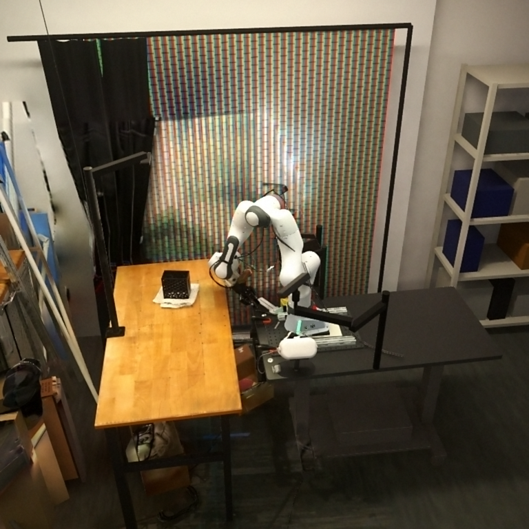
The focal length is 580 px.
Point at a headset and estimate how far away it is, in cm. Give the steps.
Position in the image: (302, 350)
Edges: (278, 346), (316, 343)
Size in the image = √((316 - 278)² + (346 - 343)²) = 38 px
True size ≈ 16.5 cm
Depth = focal length × true size / size in the image = 580 × 16.5 / 38 = 251.8 cm
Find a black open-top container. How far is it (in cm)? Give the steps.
Position in the image: (170, 277)
Edges: (162, 284), (190, 284)
Size in the image = 190 - 162 = 28 px
True size ≈ 15.0 cm
Depth = focal length × true size / size in the image = 580 × 15.0 / 28 = 310.7 cm
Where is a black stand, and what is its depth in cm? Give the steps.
Position in the image: (293, 371)
Edges: (281, 369), (314, 366)
Size in the image = √((314 - 281)² + (369 - 366)²) = 33 px
True size ≈ 15.9 cm
Depth = focal length × true size / size in the image = 580 × 15.9 / 33 = 279.5 cm
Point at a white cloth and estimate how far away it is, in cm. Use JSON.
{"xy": [193, 297], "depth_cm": 303.8}
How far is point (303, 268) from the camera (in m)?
2.646
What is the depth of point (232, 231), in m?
2.756
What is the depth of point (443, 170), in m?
3.821
